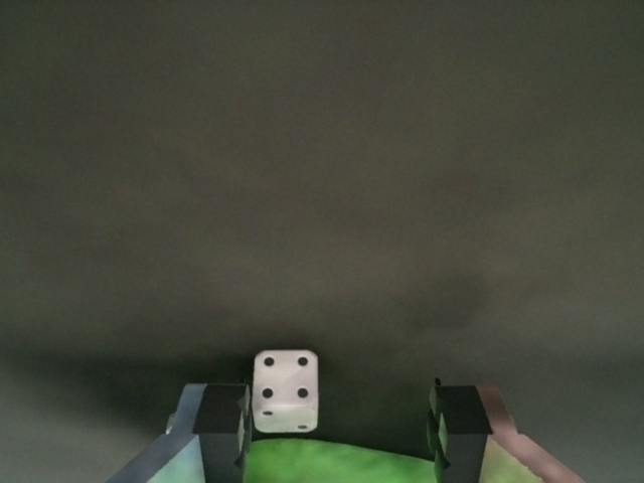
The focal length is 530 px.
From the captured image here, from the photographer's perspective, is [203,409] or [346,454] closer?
[203,409]

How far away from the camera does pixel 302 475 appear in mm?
165

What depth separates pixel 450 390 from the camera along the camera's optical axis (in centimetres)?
11.9

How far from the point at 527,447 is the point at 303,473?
0.084 m

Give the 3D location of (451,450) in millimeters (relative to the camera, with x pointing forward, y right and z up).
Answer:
(110, 27, -44)

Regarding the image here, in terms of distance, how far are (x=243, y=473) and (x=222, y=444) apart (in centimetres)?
1.1

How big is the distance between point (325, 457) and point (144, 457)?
8.4 centimetres

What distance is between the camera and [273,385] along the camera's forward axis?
12.7cm

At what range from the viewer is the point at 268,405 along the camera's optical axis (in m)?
0.124

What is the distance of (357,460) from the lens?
0.177 m

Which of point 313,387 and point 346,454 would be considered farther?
point 346,454

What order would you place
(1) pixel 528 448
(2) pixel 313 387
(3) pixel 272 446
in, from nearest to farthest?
(1) pixel 528 448 < (2) pixel 313 387 < (3) pixel 272 446

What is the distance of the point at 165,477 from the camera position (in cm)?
10.1

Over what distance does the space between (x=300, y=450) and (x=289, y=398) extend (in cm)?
5.6

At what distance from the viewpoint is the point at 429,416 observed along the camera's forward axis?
12.7cm

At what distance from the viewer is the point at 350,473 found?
17.1cm

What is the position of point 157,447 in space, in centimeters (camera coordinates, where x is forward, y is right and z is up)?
(10.5, -3.3, -4.1)
